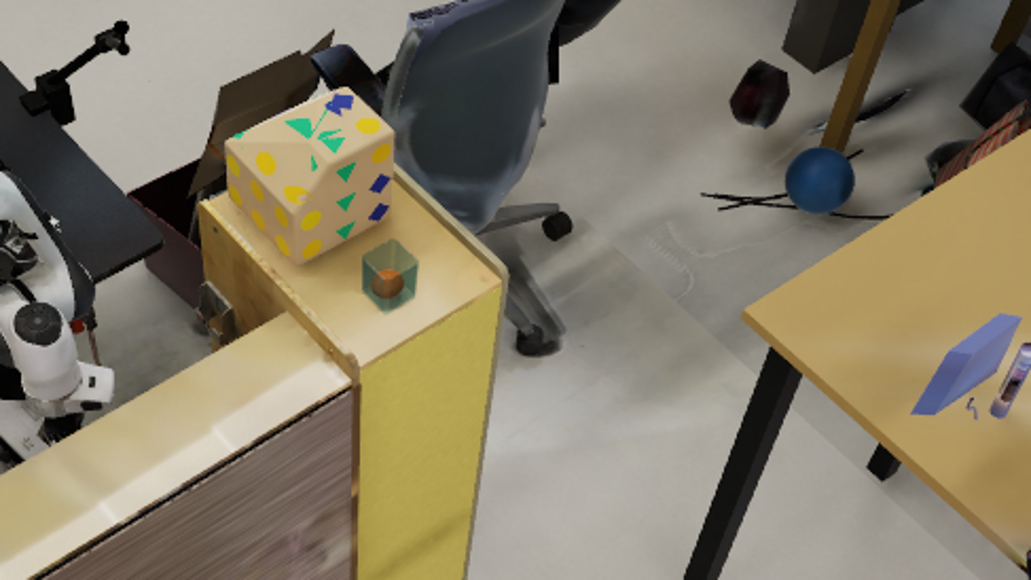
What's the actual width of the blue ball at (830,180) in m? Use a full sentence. The estimated width of the blue ball at (830,180) is 0.16 m.
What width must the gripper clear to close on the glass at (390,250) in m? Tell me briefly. The estimated width of the glass at (390,250) is 0.09 m.
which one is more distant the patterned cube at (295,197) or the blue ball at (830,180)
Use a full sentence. Of the patterned cube at (295,197) and the blue ball at (830,180), the one farther from the camera is the blue ball.
